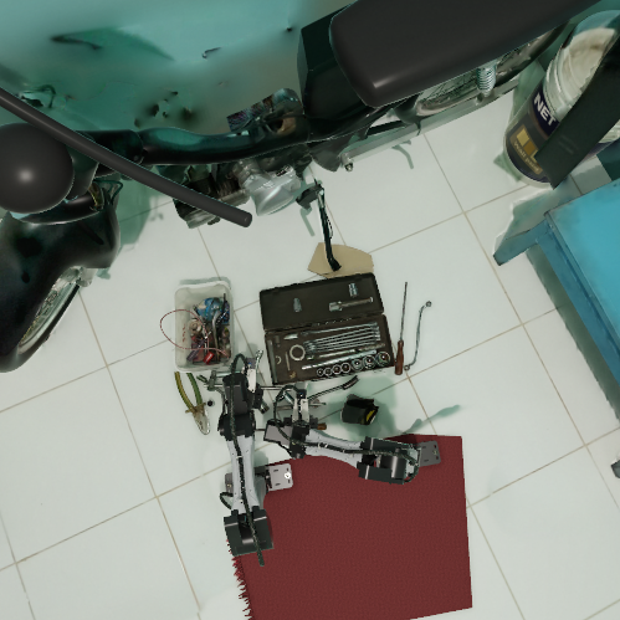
I'm trying to tell which is farther from the camera, the surface at (396, 204) or the surface at (410, 534).
Answer: surface at (396, 204)
please estimate depth for the open toolbox at (280, 307)
Answer in meters.
Answer: 1.55
Estimate depth: the surface at (570, 387). Answer in meters.
Answer: 1.55
If I drew a straight line from the surface at (570, 387) to the open toolbox at (280, 307), how long would it be in meters?
Answer: 0.99
From this vantage point, how far off is the surface at (76, 461) in meters?
Answer: 1.47
Estimate, in the real 3D scene, the distance from the surface at (351, 295) to the surface at (396, 204). Answer in meters.
Answer: 0.38
